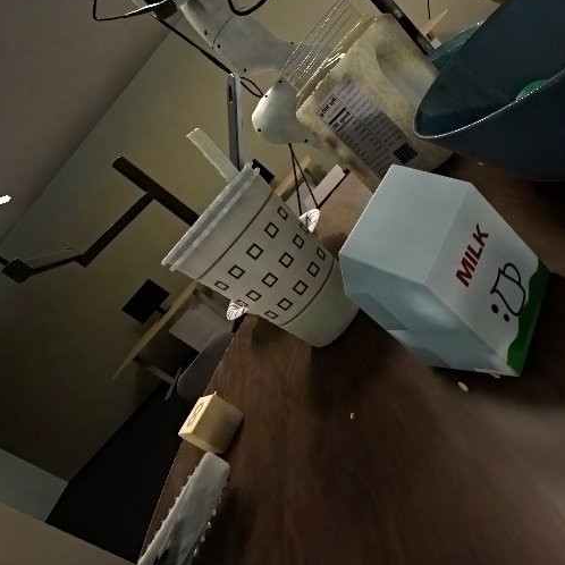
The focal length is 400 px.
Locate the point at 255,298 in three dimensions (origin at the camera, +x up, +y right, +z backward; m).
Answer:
(-0.009, -0.015, -0.260)

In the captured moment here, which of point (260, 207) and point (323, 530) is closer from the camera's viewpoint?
point (323, 530)

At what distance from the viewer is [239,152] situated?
0.817ft

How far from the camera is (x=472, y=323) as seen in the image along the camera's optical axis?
130 mm

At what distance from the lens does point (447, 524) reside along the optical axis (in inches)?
5.17

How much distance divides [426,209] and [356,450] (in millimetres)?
118

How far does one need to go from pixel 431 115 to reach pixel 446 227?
0.417ft

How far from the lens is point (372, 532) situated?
0.156 meters

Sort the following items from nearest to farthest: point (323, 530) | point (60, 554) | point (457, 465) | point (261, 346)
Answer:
1. point (457, 465)
2. point (323, 530)
3. point (261, 346)
4. point (60, 554)

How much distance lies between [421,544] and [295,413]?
0.131 meters

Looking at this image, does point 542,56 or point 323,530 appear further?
point 542,56

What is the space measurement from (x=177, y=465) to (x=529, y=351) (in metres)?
0.324

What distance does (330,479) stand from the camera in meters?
0.195

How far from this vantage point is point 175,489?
0.348m

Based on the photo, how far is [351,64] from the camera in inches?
11.07

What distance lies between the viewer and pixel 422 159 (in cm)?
31.4

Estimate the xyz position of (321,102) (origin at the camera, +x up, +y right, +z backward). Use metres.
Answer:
(0.152, 0.034, -0.316)
